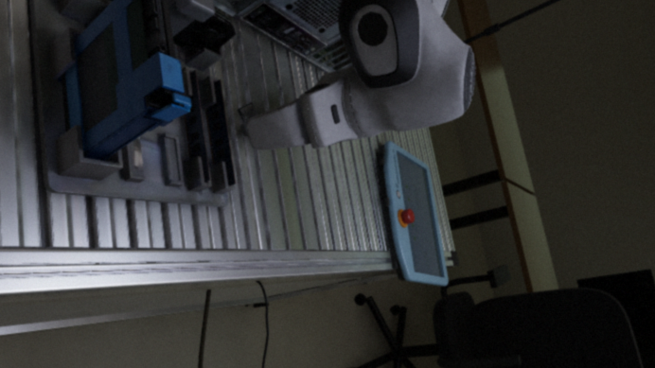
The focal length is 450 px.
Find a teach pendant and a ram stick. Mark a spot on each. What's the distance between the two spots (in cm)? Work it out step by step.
Teach pendant: pixel (411, 253), depth ≈ 90.6 cm
Ram stick: pixel (217, 121), depth ≈ 55.5 cm
Difference across the image ≈ 35.6 cm
Depth difference = 90.6 − 55.5 = 35.1 cm
Total distance = √(difference across the image² + depth difference²) = √(35.6² + 35.1²) = 50.0 cm
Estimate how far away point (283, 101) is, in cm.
72.6
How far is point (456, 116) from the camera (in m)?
0.512
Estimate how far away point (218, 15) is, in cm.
51.4
